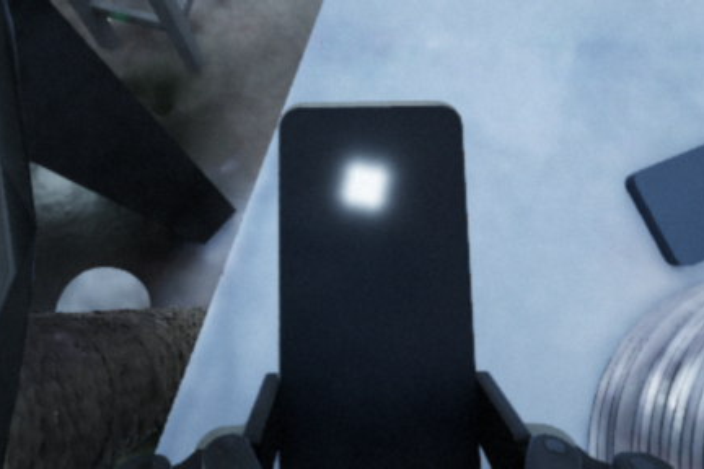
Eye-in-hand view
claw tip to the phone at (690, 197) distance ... 0.235 metres
